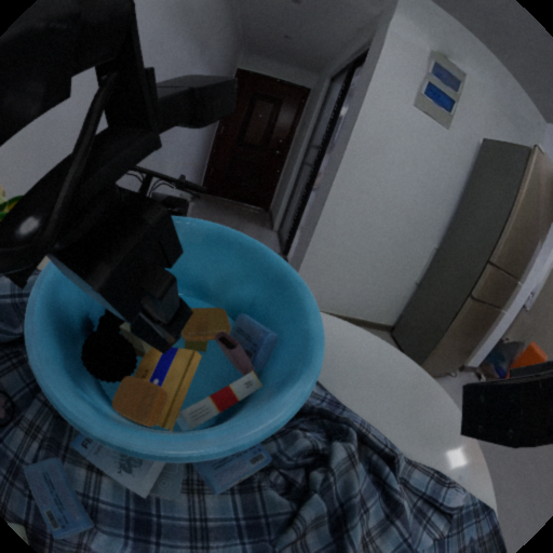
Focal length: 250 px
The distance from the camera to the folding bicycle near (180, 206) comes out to 1.271 m.
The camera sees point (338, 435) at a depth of 0.248 m.
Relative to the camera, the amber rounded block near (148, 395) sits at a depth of 0.192 m.
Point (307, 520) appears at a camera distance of 0.155 m.
